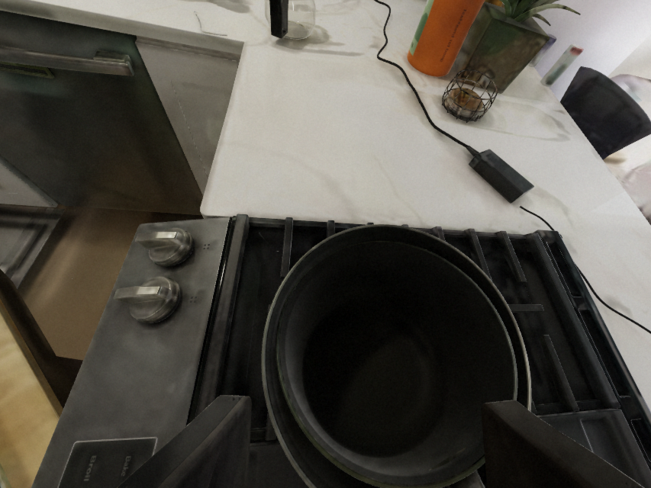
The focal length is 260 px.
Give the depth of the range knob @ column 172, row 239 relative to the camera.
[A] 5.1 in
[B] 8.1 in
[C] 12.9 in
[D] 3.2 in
C
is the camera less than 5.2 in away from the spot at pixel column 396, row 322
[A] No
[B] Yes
A
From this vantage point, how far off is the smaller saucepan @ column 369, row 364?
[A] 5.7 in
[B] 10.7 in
B
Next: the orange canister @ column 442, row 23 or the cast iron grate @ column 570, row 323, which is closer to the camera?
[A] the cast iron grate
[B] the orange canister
A
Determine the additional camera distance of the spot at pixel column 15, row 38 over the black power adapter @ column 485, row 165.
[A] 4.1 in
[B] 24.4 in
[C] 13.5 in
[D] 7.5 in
D
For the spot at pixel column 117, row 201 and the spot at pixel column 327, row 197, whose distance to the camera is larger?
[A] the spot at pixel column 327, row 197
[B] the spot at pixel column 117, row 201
B
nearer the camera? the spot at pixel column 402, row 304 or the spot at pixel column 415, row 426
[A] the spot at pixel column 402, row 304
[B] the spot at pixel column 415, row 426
B
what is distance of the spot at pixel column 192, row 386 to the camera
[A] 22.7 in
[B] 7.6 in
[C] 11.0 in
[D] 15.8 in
C
